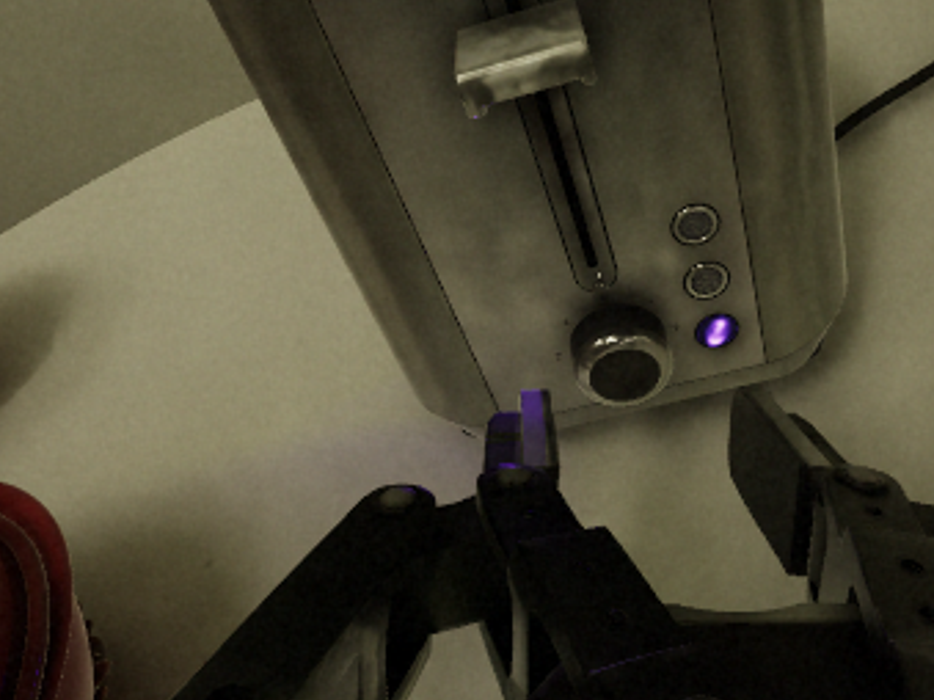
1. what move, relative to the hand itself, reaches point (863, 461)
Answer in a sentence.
For the jaws to reach point (863, 461), they need to travel 7.2 cm to the right, 2.7 cm down and 3.1 cm forward.
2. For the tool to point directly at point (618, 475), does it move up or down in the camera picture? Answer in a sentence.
Going by the hand-eye camera, the hand must shift toward point (618, 475) down.
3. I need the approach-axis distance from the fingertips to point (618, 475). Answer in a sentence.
Moving straight along its axis, the tool tip reaches the level of point (618, 475) after 5.0 cm.
